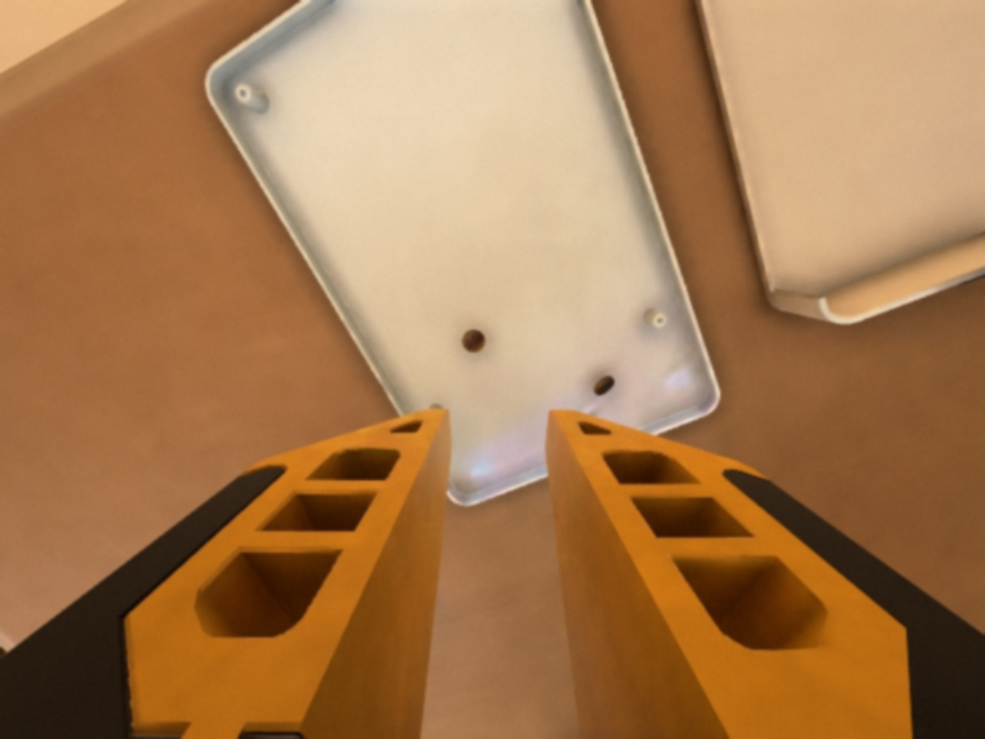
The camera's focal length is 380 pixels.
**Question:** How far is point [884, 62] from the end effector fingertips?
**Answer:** 15.2 cm

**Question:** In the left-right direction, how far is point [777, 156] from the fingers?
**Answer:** 8.7 cm right

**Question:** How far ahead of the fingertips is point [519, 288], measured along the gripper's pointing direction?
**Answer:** 6.2 cm

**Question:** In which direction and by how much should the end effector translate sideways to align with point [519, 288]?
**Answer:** 0.9 cm right

